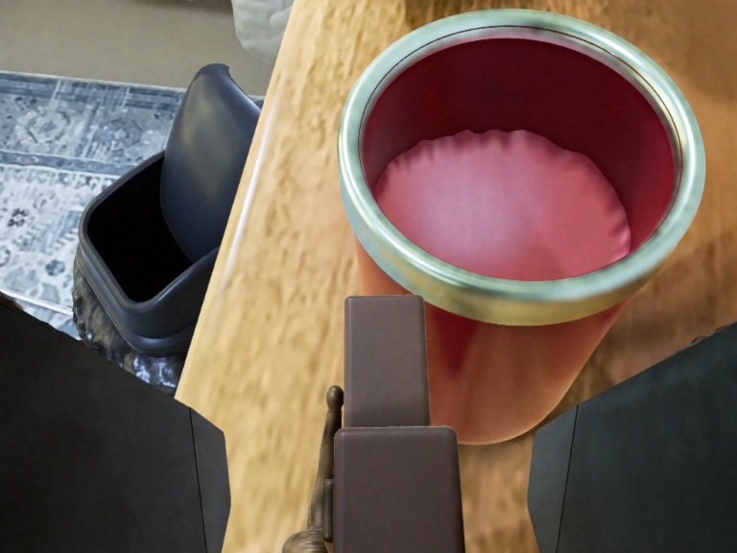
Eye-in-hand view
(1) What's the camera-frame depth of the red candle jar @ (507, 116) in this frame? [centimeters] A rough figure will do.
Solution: 19 centimetres
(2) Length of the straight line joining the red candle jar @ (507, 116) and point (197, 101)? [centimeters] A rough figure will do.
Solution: 60 centimetres
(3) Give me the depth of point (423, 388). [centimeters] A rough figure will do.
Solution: 10 centimetres
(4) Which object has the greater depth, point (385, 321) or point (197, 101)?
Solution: Point (197, 101)
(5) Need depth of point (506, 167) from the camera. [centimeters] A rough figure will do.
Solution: 20 centimetres
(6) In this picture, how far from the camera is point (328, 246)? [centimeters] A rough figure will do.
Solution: 27 centimetres
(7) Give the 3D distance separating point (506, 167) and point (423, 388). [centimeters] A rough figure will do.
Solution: 11 centimetres
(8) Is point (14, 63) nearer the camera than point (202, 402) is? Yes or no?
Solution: No
